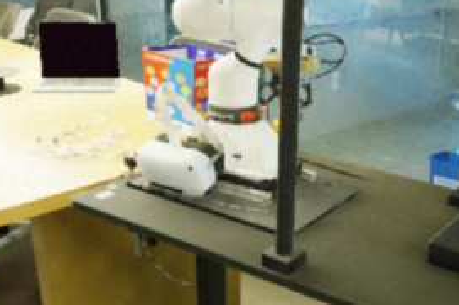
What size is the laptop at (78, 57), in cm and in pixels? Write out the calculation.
Physical size ≈ 29.9 cm
Edge pixels: (40, 57), (119, 57)
Size in the image = 119 - 40 = 79 px
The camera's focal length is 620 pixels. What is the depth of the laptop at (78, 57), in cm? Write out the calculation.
Depth = focal length * physical size / size in the image = 620 * 29.9 / 79 = 234.7 cm
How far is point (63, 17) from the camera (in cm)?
301.5
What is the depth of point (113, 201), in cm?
134.5
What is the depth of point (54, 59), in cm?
241.9
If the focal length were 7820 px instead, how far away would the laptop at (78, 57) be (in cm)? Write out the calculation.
Depth = focal length * physical size / size in the image = 7820 * 29.9 / 79 = 2959.7 cm
